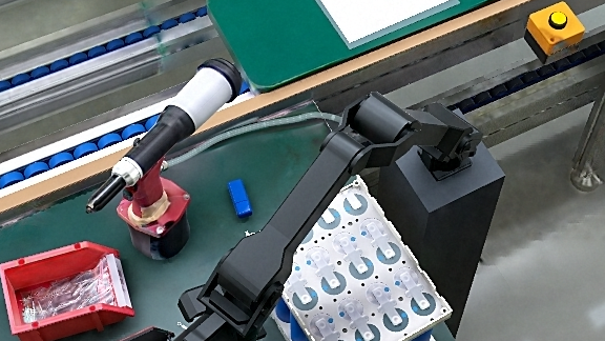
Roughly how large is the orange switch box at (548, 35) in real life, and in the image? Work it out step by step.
Real size ≈ 9.6 cm
Edge pixels: (528, 44), (579, 22)
Size in pixels = sqrt((579 - 528)^2 + (44 - 22)^2) = 56 px
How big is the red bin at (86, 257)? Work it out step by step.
Real size ≈ 15.9 cm
Edge pixels: (7, 309), (124, 278)
Size in pixels = sqrt((124 - 7)^2 + (309 - 278)^2) = 121 px
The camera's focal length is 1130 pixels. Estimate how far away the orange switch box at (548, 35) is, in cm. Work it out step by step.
Distance from the camera = focal length * real size / size in pixels = 1130 * 9.6 / 56 = 193.7 cm
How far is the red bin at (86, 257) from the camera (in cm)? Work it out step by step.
Distance from the camera = focal length * real size / size in pixels = 1130 * 15.9 / 121 = 148.5 cm
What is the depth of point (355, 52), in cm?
179.8
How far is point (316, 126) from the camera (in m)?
1.773
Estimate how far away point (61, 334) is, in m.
1.546
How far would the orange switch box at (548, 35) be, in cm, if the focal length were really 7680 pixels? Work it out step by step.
Distance from the camera = focal length * real size / size in pixels = 7680 * 9.6 / 56 = 1316.6 cm
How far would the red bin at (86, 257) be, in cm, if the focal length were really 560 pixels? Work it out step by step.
Distance from the camera = focal length * real size / size in pixels = 560 * 15.9 / 121 = 73.6 cm
